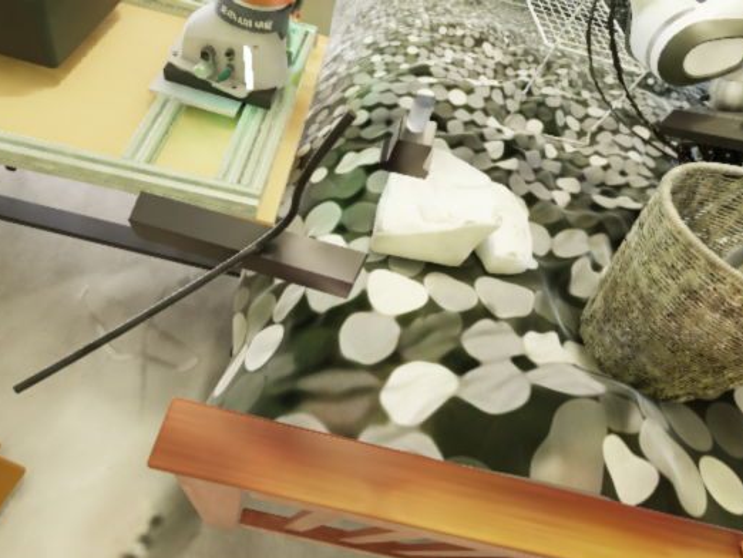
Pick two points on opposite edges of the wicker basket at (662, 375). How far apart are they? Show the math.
Real size ≈ 32.4 cm
Edge pixels: (683, 165), (683, 401)
Apparent size = 401 - 165 = 236 px
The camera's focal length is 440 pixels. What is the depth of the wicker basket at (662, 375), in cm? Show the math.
Distance from the camera = focal length · real size / apparent size = 440 · 32.4 / 236 = 60.4 cm
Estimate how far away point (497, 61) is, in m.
1.125
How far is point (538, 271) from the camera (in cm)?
75.8
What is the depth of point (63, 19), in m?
0.761
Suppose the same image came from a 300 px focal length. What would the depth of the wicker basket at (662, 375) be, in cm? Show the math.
Distance from the camera = focal length · real size / apparent size = 300 · 32.4 / 236 = 41.2 cm
